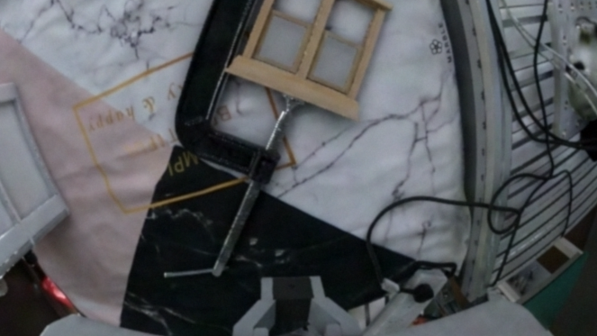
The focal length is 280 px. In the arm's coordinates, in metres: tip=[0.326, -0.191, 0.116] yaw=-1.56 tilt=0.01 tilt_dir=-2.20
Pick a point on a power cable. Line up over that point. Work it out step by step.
Power cable: at (408, 198)
Spot straight below the gripper: (275, 160)
Offset right in the image ≈ 0.183 m
Offset up in the image ≈ -0.062 m
Image right, in the arm's axes = (cos(yaw), sin(yaw)) = (cos(-1.56), sin(-1.56)) = (0.011, -1.000)
Image up, in the arm's axes = (-sin(yaw), cos(yaw)) = (1.000, 0.011)
Move = offset right * image right + offset up * image up = 0.183 * (0.011, -1.000) + (-0.062) * (1.000, 0.011) = (-0.060, -0.184) m
Target = tip + move = (0.326, -0.191) + (-0.060, -0.184) = (0.266, -0.375) m
Distance to move = sqrt((-0.060)^2 + (-0.184)^2) = 0.194 m
Lined up before moving (within 0.02 m)? 0.194 >= 0.02, so no
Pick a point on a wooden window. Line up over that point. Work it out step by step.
Wooden window: at (304, 51)
Spot straight below the gripper: (275, 160)
Offset right in the image ≈ 0.031 m
Offset up in the image ≈ 0.122 m
Image right, in the arm's axes = (cos(yaw), sin(yaw)) = (cos(-1.56), sin(-1.56)) = (0.011, -1.000)
Image up, in the arm's axes = (-sin(yaw), cos(yaw)) = (1.000, 0.011)
Move = offset right * image right + offset up * image up = 0.031 * (0.011, -1.000) + 0.122 * (1.000, 0.011) = (0.122, -0.030) m
Target = tip + move = (0.326, -0.191) + (0.122, -0.030) = (0.448, -0.221) m
Distance to move = sqrt(0.122^2 + (-0.030)^2) = 0.126 m
Lined up before moving (within 0.02 m)? 0.126 >= 0.02, so no
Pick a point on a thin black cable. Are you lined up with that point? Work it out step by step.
Thin black cable: at (515, 222)
Spot straight below the gripper: (275, 160)
Offset right in the image ≈ 0.339 m
Offset up in the image ≈ -0.079 m
Image right, in the arm's axes = (cos(yaw), sin(yaw)) = (cos(-1.56), sin(-1.56)) = (0.011, -1.000)
Image up, in the arm's axes = (-sin(yaw), cos(yaw)) = (1.000, 0.011)
Move = offset right * image right + offset up * image up = 0.339 * (0.011, -1.000) + (-0.079) * (1.000, 0.011) = (-0.075, -0.340) m
Target = tip + move = (0.326, -0.191) + (-0.075, -0.340) = (0.251, -0.531) m
Distance to move = sqrt((-0.075)^2 + (-0.340)^2) = 0.348 m
Lined up (within 0.02 m)? 0.348 >= 0.02, so no
